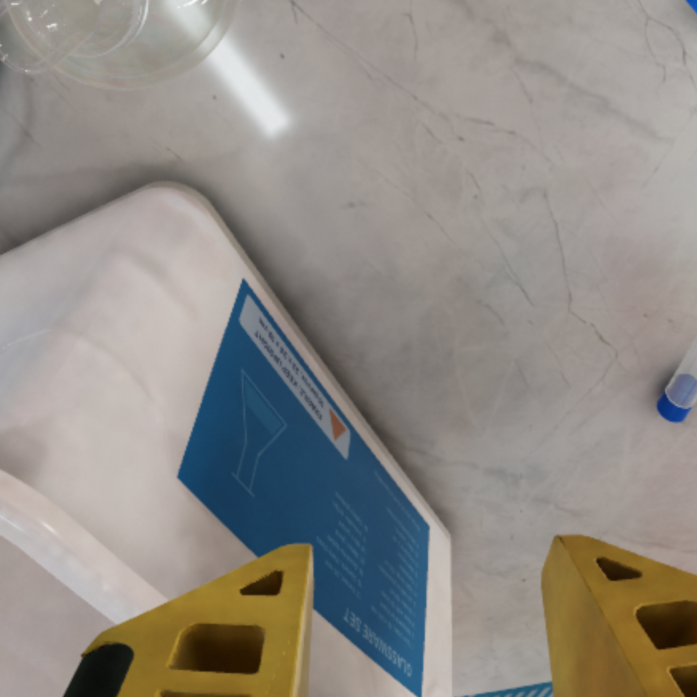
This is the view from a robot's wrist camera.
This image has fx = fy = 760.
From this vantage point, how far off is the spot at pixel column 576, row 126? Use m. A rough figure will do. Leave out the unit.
0.25
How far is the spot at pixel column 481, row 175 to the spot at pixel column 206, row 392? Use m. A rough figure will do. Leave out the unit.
0.13
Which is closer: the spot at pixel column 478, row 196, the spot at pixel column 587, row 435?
spot at pixel column 478, row 196
